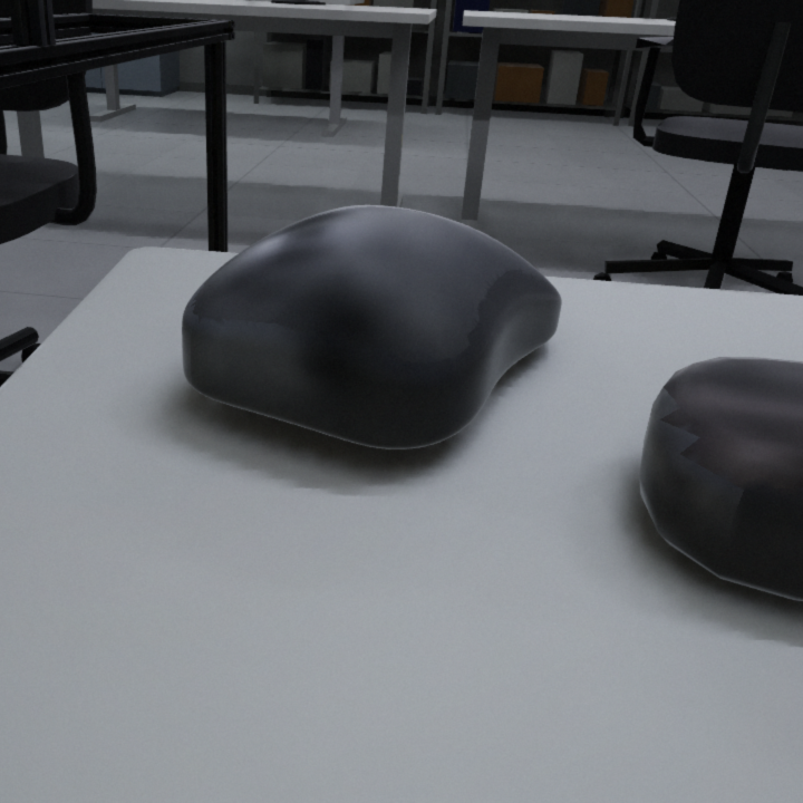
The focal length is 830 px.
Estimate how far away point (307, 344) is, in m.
0.15
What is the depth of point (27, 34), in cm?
52.9
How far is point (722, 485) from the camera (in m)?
0.12
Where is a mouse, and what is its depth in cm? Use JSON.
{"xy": [318, 344], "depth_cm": 14.8}
